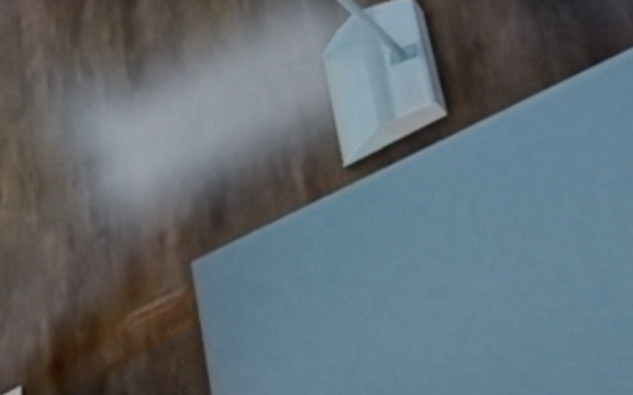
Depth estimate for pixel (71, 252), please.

Roughly 2.56 m.

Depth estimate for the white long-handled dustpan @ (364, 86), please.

Roughly 2.17 m.

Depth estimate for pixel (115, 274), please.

Roughly 2.46 m.

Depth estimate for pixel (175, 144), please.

Roughly 2.45 m.

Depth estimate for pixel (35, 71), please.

Roughly 2.80 m.

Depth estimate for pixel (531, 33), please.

Roughly 1.98 m.

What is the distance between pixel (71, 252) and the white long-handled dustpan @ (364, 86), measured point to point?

Roughly 0.84 m.

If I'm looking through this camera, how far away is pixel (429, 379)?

Roughly 1.05 m.

